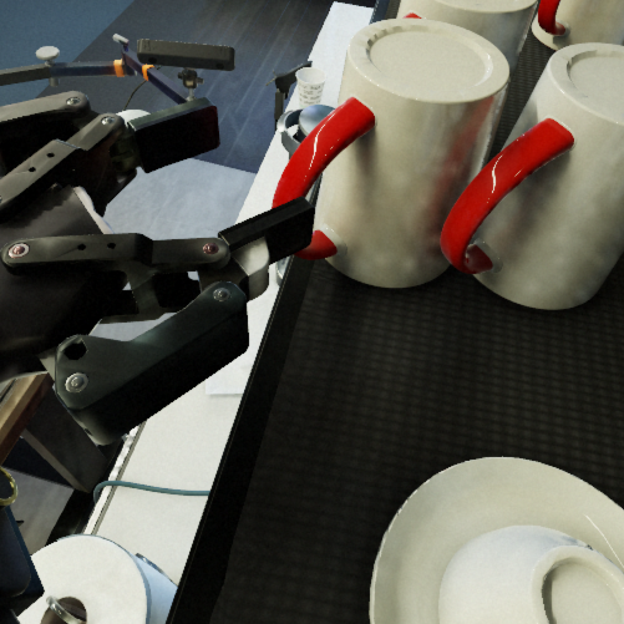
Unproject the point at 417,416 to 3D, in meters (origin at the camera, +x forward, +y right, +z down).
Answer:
(0.240, 0.051, 0.050)

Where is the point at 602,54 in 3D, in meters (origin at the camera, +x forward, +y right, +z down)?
(0.238, 0.138, -0.122)

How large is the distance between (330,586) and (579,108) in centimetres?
21.9

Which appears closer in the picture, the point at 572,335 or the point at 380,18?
the point at 572,335

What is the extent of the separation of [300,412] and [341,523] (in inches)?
2.08

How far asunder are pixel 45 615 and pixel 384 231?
0.476 m

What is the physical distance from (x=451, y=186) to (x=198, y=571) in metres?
0.199

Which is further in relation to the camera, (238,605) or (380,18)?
(380,18)

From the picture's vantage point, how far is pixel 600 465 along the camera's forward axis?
23.2cm

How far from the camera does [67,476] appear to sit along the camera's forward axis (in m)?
1.412

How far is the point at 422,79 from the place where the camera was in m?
0.214

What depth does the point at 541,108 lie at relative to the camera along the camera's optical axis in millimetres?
226

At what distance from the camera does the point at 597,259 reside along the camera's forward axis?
254 mm

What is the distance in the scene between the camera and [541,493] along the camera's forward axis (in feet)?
0.685

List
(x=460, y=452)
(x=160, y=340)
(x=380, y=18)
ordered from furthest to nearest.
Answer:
(x=380, y=18), (x=460, y=452), (x=160, y=340)

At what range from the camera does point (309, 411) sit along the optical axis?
23.8 centimetres

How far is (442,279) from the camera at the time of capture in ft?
0.962
